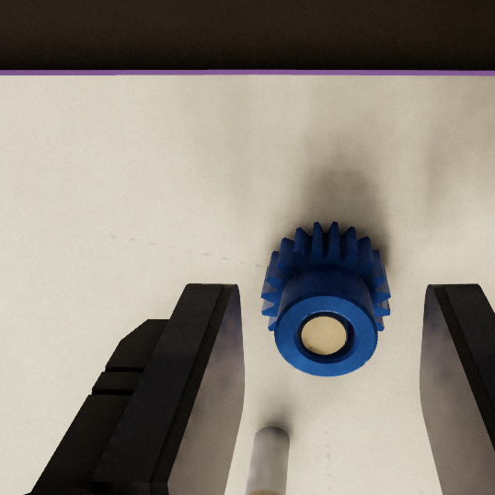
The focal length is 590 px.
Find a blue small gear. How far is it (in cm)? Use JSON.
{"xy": [345, 291], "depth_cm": 8.9}
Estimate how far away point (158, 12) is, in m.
0.099
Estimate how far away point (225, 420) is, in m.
0.076
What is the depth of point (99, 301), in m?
0.111
